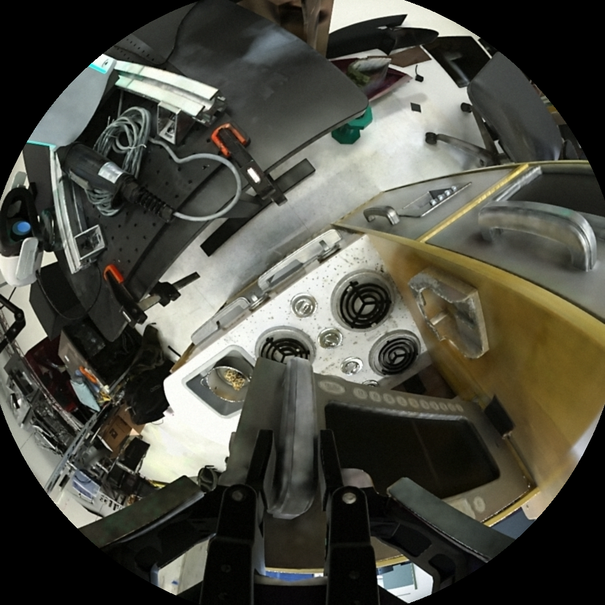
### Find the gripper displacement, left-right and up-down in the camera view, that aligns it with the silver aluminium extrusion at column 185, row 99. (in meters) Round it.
left 0.12, up 0.28

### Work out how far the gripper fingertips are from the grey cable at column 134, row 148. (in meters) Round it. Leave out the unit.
0.34

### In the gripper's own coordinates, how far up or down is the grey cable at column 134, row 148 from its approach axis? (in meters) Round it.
up 0.25

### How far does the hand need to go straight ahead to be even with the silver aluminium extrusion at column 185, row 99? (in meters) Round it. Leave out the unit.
0.08

